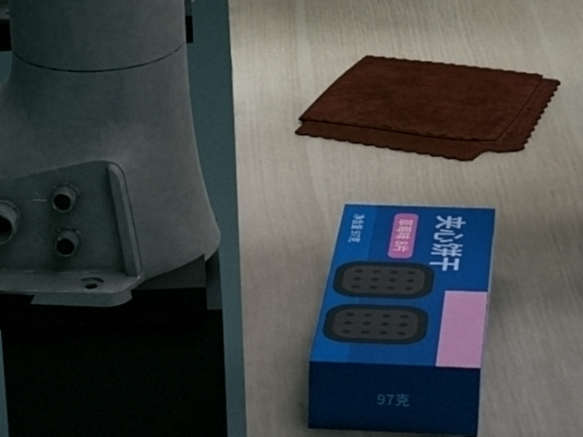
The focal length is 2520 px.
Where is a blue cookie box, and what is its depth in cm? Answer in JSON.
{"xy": [406, 354], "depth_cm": 141.5}
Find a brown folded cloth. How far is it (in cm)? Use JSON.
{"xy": [448, 151], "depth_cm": 179.5}
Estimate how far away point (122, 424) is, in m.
1.609
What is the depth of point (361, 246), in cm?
155.1
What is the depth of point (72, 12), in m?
1.524
